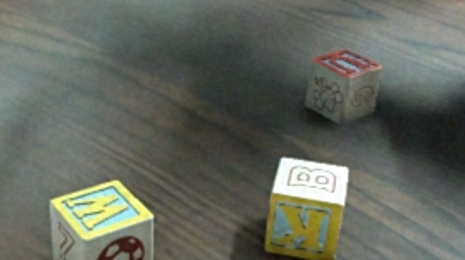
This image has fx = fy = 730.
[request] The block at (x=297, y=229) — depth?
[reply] 0.300m
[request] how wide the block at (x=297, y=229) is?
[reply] 0.029m
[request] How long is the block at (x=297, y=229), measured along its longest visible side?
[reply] 0.041m
